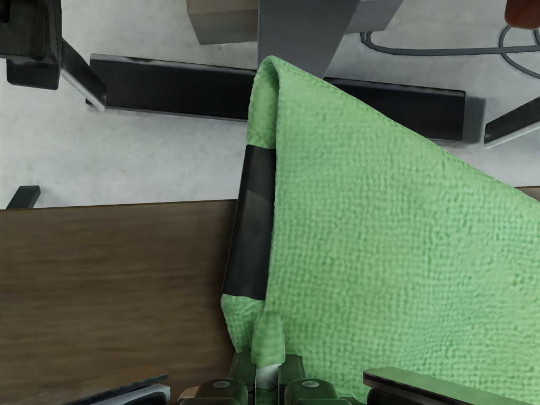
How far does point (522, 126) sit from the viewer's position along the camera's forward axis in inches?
13.34

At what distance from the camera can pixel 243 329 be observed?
179 millimetres

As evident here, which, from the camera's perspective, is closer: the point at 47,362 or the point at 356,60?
the point at 47,362

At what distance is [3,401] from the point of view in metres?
0.185

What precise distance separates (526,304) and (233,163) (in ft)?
2.439

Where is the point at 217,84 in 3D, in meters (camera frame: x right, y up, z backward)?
(-0.081, 0.182, -0.880)

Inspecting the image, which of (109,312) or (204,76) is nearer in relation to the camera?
(109,312)

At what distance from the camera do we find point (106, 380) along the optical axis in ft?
0.409

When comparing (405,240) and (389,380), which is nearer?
(389,380)

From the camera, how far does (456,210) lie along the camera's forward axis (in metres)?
0.175

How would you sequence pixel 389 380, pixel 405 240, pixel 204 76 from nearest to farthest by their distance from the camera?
pixel 389 380
pixel 405 240
pixel 204 76

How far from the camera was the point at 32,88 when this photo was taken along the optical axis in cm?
90.3

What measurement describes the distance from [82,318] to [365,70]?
0.808m

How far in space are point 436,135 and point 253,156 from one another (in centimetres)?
76.1

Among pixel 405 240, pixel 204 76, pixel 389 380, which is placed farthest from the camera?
pixel 204 76

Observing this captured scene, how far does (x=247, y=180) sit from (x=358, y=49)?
799mm

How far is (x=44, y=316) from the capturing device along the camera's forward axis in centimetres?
18.7

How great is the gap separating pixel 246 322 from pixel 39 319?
0.223 ft

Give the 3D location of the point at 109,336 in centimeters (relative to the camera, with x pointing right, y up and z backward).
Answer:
(-5.3, -4.4, -18.7)

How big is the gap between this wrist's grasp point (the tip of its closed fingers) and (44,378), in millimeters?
73

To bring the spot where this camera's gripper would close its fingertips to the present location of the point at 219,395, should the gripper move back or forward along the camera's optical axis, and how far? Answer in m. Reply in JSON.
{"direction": "back", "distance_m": 0.052}

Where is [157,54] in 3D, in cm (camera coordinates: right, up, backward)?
(-18.0, 23.6, -91.3)

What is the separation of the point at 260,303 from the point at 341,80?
0.749 metres

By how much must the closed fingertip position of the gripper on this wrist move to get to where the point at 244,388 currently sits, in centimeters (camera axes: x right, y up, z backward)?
(-0.5, 1.3, 4.6)

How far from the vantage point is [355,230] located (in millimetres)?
176

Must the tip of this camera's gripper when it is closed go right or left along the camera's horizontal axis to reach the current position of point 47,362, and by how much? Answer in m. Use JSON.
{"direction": "left", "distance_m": 0.072}

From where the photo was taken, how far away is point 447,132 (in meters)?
0.888
